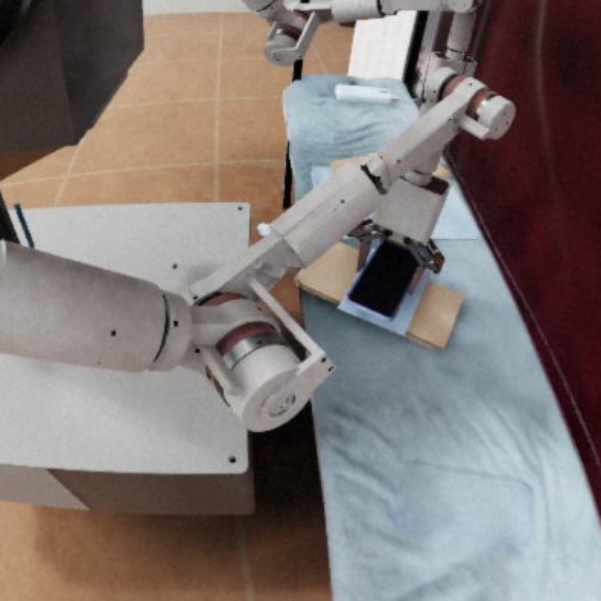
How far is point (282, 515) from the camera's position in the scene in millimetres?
904

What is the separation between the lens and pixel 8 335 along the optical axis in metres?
0.227

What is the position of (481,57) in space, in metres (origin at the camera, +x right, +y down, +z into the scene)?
(0.518, -0.726, 1.181)

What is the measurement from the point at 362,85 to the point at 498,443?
3.475 ft

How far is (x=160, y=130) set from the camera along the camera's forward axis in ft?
6.233

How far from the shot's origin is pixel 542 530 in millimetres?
472

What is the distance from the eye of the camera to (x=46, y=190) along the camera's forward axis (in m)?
1.586

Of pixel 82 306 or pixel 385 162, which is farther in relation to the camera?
pixel 385 162

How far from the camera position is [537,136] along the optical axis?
38.88 inches

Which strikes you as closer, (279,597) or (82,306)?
(82,306)

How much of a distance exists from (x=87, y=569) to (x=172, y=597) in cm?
18.9

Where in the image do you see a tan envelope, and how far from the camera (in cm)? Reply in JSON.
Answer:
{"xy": [425, 323], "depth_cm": 67.8}

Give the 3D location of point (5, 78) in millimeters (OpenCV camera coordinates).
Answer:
(-252, -184, 310)

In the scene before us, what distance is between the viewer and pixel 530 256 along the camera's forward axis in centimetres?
108.1

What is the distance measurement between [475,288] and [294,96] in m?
0.748

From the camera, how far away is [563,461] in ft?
1.763

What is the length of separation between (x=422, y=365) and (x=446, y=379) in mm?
40

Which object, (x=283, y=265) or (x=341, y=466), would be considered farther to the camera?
(x=341, y=466)
